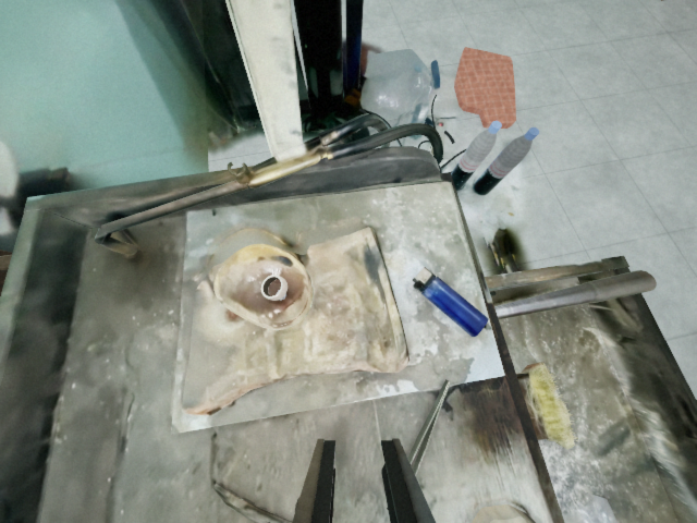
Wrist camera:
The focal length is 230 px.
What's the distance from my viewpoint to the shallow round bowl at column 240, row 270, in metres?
Approximately 0.216 metres.

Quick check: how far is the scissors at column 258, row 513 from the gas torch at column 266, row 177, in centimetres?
Approximately 29.4 centimetres.

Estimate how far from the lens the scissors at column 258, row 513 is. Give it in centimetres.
Approximately 19.5 centimetres.

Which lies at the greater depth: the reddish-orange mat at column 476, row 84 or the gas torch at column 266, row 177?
The reddish-orange mat.

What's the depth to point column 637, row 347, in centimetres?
Approximately 30.5 centimetres.

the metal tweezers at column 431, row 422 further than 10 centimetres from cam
Yep.

